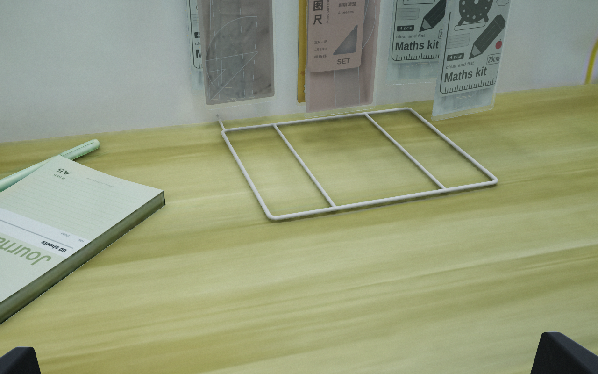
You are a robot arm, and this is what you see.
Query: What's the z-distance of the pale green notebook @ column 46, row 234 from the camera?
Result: 0.539 m
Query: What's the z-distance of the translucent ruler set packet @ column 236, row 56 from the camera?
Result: 0.671 m
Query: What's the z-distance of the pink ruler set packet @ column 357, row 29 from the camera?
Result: 0.645 m
